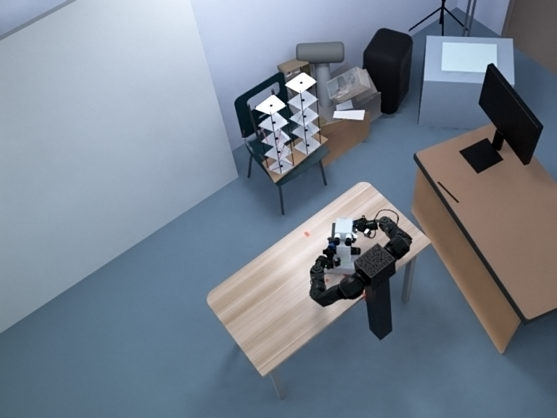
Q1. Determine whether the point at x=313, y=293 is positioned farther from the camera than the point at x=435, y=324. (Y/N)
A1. N

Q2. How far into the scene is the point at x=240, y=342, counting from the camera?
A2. 3.30 m

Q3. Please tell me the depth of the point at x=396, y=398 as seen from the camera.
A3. 3.77 m

